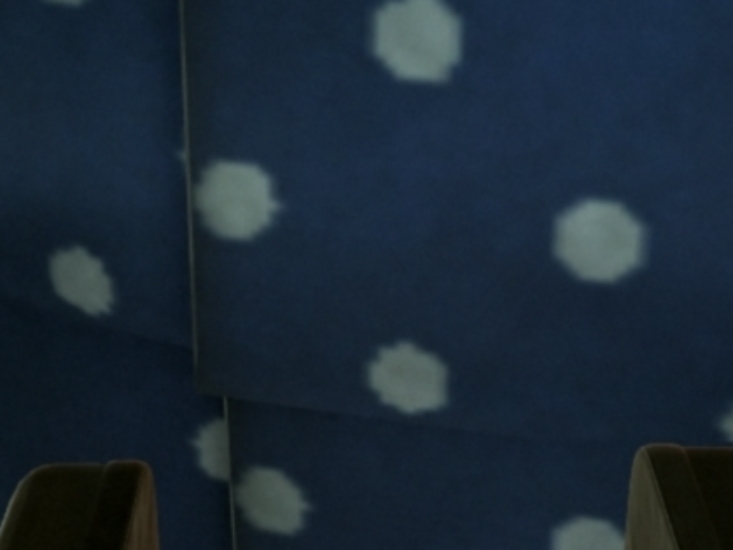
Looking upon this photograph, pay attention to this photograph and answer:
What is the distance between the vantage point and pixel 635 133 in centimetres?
14.1

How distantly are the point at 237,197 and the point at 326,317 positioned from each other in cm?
1.5

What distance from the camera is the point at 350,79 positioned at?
146 mm

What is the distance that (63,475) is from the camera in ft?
0.238

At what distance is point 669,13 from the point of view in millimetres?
136

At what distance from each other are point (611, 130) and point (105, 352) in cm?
6.8

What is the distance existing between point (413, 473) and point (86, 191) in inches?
1.85

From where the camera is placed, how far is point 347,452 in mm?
167

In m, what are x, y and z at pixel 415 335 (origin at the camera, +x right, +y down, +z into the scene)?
(0.005, 0.006, 0.155)

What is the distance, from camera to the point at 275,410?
0.550 ft

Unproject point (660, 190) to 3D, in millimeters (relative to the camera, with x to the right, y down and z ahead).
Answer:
(27, -8, 142)

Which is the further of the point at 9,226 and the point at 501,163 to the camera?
the point at 9,226

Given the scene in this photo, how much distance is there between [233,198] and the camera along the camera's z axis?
0.154 metres

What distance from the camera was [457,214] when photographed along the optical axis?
14.8 cm

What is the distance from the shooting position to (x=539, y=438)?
0.159 m

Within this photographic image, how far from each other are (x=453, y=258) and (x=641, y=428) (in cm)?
2.6

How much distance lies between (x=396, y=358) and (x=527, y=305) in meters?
0.015

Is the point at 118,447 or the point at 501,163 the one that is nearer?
the point at 501,163

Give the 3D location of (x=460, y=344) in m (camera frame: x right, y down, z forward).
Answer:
(0.009, 0.007, 0.154)

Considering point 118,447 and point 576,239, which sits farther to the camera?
point 118,447

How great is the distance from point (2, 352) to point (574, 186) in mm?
77
